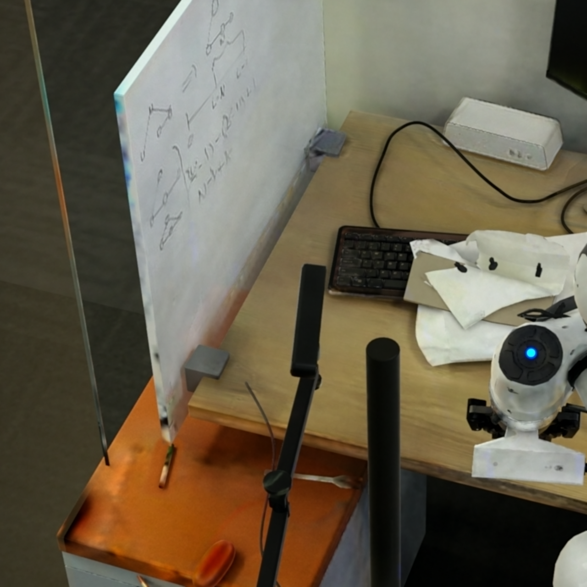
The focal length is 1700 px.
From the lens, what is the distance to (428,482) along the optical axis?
3246 millimetres

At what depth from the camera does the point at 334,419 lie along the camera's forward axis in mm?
2410

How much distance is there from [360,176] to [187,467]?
0.584 meters

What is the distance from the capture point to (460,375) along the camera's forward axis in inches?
96.94

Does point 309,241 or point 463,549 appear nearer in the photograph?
point 309,241

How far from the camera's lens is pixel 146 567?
96.21 inches

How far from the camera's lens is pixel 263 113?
2623 mm

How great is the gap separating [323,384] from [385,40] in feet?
2.403

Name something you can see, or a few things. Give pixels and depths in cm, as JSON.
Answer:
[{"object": "crumpled white sheet", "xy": [513, 269], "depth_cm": 250.3}, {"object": "small white box", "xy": [503, 128], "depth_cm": 279.1}, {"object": "spoon", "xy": [344, 480], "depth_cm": 252.6}]

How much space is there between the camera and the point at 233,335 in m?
2.542

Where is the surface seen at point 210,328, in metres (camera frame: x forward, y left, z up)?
(2.592, 0.127, -0.054)

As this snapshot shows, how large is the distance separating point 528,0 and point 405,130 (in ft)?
1.005

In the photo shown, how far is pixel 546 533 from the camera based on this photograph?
3144mm

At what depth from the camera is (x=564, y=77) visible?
2669 millimetres

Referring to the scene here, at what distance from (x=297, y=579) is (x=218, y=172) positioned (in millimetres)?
598

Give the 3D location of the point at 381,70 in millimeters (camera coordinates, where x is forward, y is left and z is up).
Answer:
(2958, -153, 388)

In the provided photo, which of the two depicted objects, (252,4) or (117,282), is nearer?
(252,4)
